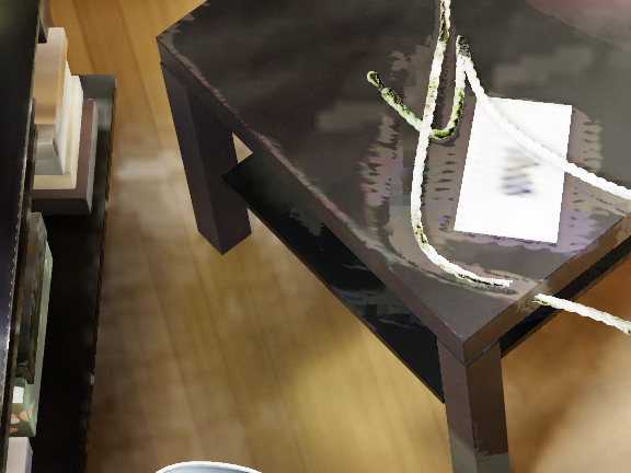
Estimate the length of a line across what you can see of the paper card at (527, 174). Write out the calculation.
Physical size ≈ 11.1 cm
Edge pixels: (465, 164), (562, 180)
Size in pixels = sqrt((562 - 465)^2 + (180 - 164)^2) = 98 px
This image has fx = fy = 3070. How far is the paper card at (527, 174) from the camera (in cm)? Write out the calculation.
Depth = focal length * physical size / size in pixels = 3070 * 11.1 / 98 = 347.7 cm
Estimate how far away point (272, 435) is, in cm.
376.9
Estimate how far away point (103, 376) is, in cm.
382.5
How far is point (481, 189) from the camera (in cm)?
341.8
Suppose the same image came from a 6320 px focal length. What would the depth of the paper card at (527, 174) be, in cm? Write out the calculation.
Depth = focal length * physical size / size in pixels = 6320 * 11.1 / 98 = 715.8 cm
